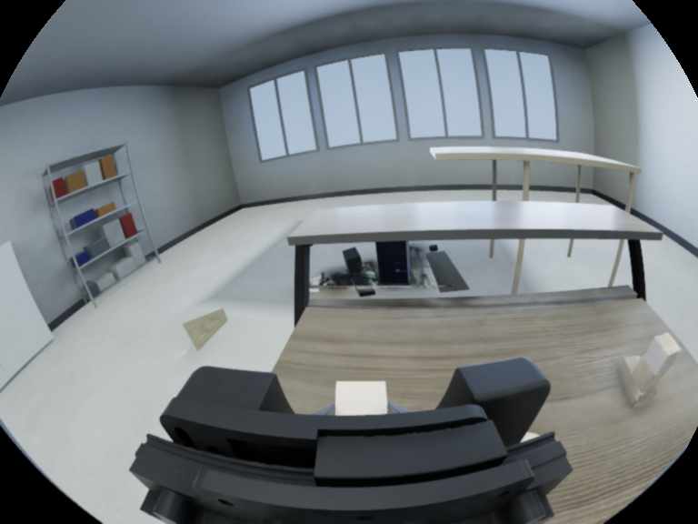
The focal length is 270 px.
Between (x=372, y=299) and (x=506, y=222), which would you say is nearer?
(x=506, y=222)

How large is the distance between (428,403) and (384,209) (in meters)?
0.312

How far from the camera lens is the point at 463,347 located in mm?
303

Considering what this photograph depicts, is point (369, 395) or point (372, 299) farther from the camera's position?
point (372, 299)

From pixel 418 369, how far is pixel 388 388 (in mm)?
44

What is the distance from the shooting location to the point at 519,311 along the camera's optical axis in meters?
0.338

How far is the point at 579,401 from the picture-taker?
18.1 centimetres

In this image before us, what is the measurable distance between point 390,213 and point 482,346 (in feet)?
0.801

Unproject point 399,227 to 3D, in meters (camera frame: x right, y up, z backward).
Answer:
(0.068, 0.046, -0.350)

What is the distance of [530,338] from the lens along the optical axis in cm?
28.5

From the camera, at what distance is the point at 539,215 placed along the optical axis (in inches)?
13.03

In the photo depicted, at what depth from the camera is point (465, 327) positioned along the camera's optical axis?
33.5cm

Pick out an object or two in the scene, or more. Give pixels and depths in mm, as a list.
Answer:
- wooden base block (628, 367): 164 mm

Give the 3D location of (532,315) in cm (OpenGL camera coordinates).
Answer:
(27.1, -7.9, -32.4)

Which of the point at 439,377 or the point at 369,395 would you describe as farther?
the point at 439,377

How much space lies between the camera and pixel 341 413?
0.128 m

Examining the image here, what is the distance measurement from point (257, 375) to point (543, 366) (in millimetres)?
331

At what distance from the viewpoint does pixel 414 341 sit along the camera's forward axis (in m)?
0.331
